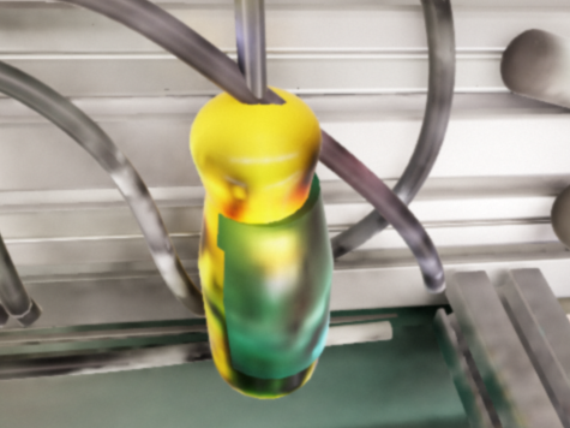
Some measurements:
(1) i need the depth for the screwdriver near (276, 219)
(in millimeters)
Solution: ~149 mm
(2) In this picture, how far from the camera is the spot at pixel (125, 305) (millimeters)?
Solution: ~210 mm
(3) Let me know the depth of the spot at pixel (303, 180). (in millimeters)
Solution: ~143 mm
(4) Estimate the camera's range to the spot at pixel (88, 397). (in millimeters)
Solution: ~238 mm
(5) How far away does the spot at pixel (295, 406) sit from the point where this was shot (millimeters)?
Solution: ~267 mm
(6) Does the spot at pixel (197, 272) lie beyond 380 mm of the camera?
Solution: nope
